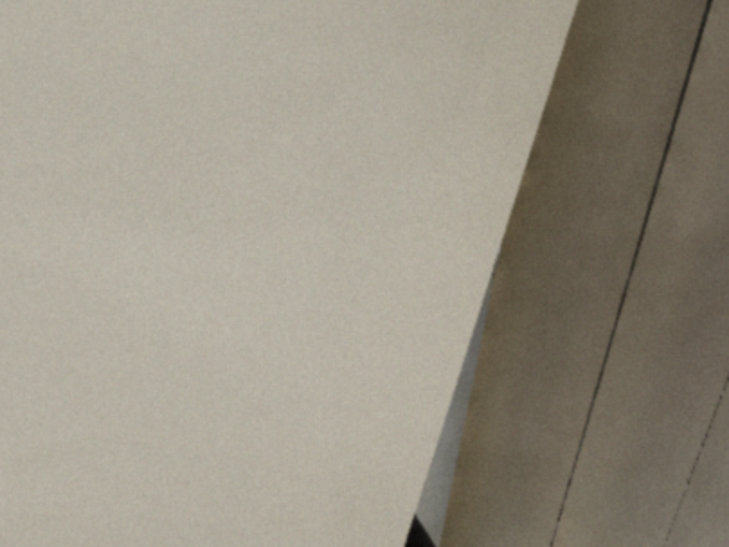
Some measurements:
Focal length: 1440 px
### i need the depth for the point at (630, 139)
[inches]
4.2

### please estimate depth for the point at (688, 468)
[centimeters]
13.4

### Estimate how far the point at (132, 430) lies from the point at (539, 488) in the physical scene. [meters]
0.105

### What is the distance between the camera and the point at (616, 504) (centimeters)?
13.7

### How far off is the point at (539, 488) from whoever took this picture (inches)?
5.3

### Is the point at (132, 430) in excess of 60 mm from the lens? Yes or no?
No.

